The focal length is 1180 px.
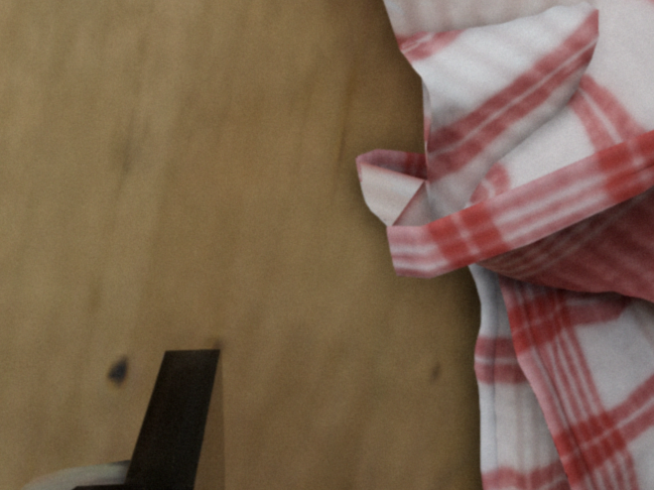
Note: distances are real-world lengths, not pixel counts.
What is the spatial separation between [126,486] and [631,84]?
0.111m

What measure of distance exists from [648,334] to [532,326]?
0.032m

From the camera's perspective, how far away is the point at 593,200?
0.584 ft

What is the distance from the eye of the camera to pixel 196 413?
134 mm

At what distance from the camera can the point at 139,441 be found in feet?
0.420

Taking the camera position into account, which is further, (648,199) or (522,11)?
(648,199)

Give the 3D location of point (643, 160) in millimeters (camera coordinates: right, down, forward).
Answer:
(46, -12, 173)

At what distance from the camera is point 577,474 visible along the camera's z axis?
21.6 cm

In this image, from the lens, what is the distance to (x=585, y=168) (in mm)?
176

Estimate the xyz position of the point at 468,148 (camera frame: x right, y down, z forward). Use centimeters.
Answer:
(2.4, -1.6, 20.2)

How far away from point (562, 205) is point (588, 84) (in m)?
0.027

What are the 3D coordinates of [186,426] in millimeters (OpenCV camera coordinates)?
(-16, 20, 131)

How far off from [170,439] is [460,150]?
91mm

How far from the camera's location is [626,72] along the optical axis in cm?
18.7

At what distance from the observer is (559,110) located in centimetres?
20.2

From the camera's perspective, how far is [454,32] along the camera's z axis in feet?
0.648

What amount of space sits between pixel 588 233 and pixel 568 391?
0.101 feet

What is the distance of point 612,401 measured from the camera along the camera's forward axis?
231mm
